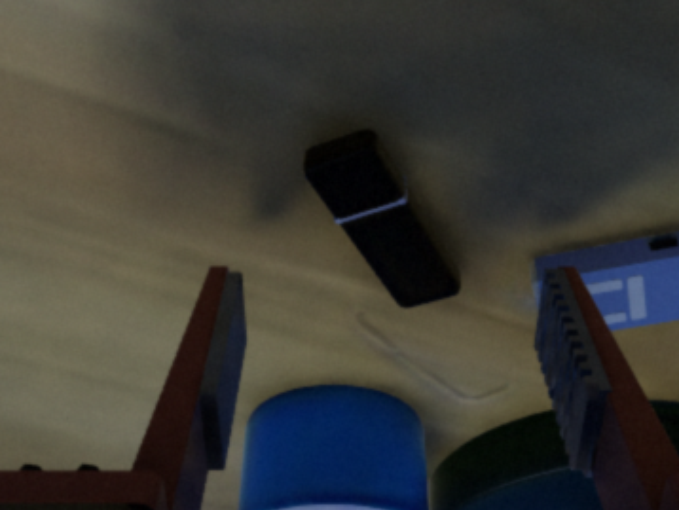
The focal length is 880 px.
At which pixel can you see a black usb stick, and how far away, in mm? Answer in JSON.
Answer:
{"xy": [365, 163], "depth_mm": 190}

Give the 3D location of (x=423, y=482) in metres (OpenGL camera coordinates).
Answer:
(0.027, -0.071, -0.274)

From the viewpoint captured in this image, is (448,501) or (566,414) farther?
(448,501)

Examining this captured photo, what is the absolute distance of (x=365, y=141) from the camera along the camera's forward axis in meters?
0.189

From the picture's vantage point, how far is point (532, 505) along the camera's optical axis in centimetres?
29.4

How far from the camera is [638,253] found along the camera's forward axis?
0.213 metres

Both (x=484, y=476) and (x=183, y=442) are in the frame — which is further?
(x=484, y=476)

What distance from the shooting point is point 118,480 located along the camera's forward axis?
11.8cm

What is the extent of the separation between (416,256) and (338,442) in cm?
7.5

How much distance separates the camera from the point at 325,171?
192 millimetres

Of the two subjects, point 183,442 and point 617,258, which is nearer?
point 183,442

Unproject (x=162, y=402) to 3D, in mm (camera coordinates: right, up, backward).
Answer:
(-30, -25, -146)

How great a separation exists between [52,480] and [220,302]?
61 millimetres

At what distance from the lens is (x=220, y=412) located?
154 millimetres

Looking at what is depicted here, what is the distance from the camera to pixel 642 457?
134mm

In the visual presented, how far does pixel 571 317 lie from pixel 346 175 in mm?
58

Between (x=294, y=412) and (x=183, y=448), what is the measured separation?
0.445 ft

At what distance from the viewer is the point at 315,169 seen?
192 millimetres
